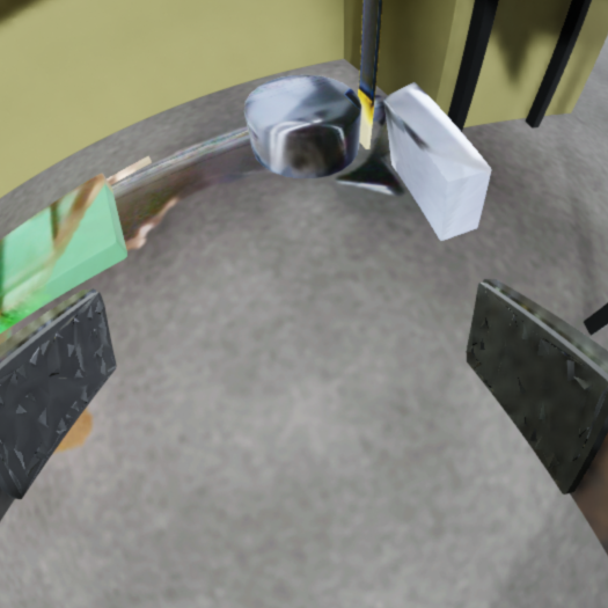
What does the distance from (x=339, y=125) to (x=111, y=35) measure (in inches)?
21.64

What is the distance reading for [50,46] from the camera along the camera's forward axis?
57.0 centimetres

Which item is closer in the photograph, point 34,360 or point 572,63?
point 34,360

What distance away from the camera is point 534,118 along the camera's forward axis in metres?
0.784

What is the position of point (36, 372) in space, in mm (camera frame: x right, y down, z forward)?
(-50, 11, 59)

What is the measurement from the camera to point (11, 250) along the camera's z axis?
1.393ft

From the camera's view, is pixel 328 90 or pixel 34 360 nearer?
pixel 34 360

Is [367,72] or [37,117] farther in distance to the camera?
[37,117]

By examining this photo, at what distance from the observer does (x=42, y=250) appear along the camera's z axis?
417mm

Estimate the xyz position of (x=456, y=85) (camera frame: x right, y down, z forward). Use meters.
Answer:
(0.308, -0.444, 0.647)

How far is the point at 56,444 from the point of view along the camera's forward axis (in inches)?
2.45

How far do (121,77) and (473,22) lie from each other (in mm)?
746

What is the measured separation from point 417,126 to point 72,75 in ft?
2.422

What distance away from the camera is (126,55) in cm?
68.7

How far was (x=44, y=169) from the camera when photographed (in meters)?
0.812

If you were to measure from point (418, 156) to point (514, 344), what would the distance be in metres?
0.571

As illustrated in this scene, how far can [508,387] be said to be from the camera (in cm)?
7.4
